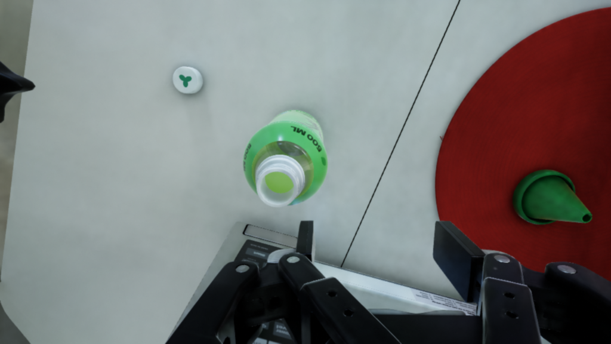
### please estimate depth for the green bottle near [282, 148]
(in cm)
21.5 cm

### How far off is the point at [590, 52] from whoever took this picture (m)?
0.348 m

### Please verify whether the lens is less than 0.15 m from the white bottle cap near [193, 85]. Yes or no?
no

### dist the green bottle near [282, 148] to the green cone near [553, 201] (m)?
0.331 m

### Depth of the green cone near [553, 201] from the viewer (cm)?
35.3 cm

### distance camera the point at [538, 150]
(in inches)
14.9 in

